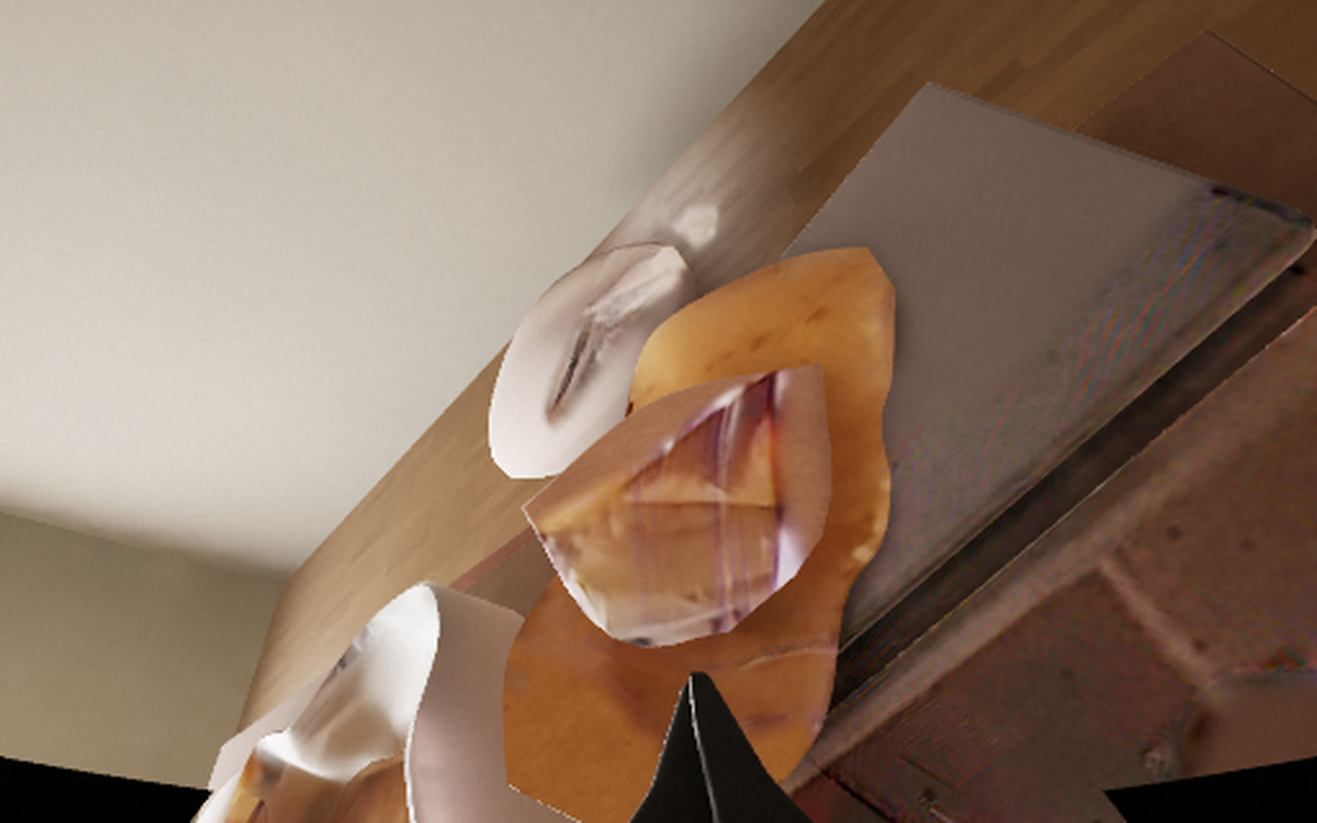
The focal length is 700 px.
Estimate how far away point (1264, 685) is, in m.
0.226
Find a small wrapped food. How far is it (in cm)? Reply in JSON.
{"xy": [641, 492], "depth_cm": 35.7}
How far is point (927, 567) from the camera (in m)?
0.285
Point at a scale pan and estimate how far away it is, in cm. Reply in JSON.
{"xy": [1063, 250], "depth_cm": 28.7}
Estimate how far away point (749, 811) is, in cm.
7.8
